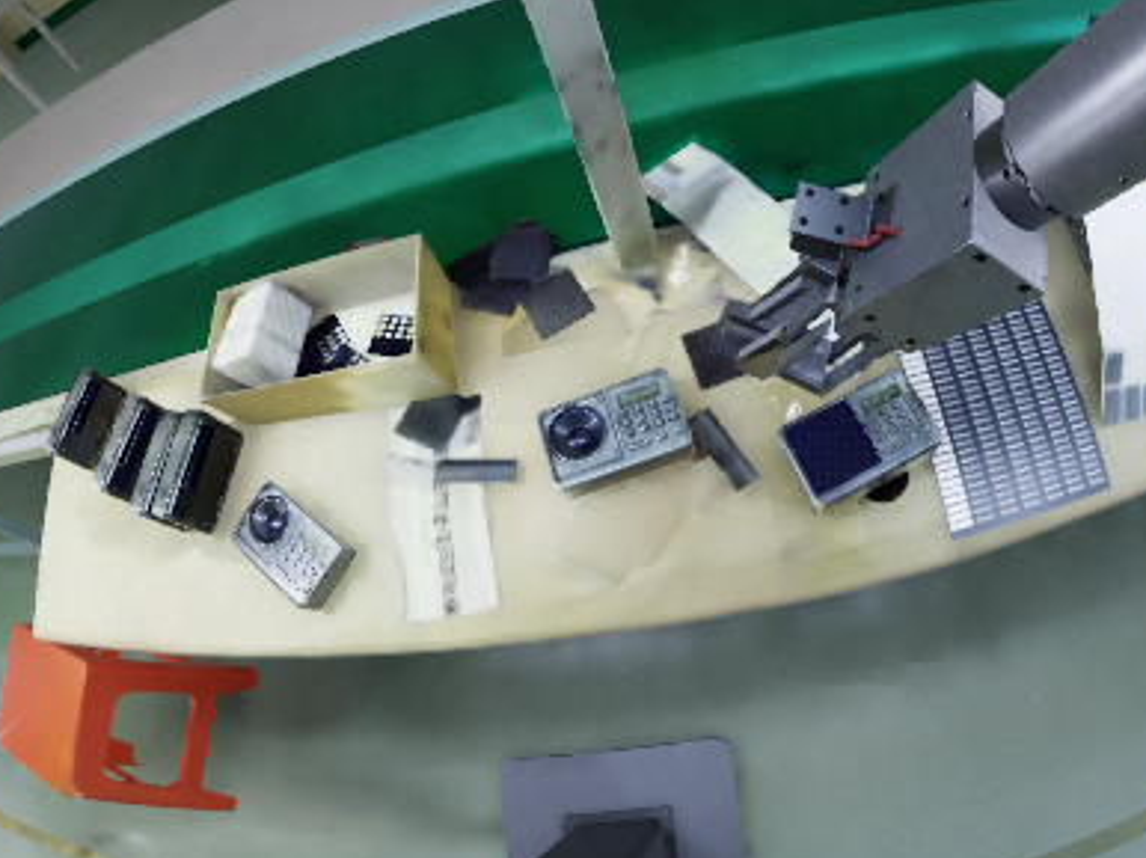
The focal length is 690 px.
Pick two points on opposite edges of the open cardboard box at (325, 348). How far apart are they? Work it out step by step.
Physical size ≈ 14.1 cm
Opposite edges: (310, 264), (338, 412)
Size in pixels = √((338 - 310)² + (412 - 264)²) = 151 px
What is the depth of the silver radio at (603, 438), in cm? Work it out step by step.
Physical size ≈ 10.9 cm
Opposite edges: (546, 459), (682, 410)
Size in pixels = √((682 - 546)² + (459 - 410)²) = 145 px
Depth = focal length · physical size / size in pixels = 690 · 10.9 / 145 = 51.9 cm
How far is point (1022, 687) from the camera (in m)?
0.880
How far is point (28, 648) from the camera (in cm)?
100.0
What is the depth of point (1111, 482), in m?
0.385
